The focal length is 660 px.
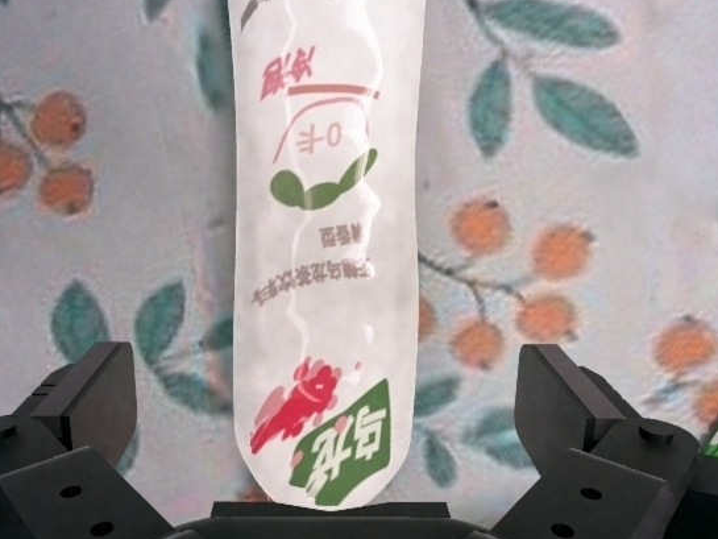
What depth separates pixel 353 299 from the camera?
0.190 metres

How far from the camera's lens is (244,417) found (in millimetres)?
210

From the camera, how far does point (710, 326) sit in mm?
260

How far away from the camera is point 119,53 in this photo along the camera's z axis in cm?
22.6

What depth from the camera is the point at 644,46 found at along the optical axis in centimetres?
23.4

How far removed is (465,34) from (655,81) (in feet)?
0.224

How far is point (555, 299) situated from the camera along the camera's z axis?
0.255 metres

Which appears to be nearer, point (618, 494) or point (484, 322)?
point (618, 494)

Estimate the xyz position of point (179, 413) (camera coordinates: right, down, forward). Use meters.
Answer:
(-0.071, 0.057, 0.260)

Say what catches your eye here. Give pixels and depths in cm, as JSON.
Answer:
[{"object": "white drink bottle", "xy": [341, 194], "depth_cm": 18.4}]

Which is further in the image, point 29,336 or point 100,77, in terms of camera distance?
point 29,336

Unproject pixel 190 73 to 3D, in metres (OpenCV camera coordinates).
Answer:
(-0.059, -0.069, 0.229)

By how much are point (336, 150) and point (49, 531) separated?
13.0 cm

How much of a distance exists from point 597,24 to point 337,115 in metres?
0.110

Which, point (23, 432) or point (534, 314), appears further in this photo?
point (534, 314)

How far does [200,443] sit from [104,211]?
99mm

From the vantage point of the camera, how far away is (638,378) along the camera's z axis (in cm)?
26.4

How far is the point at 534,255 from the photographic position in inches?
9.85
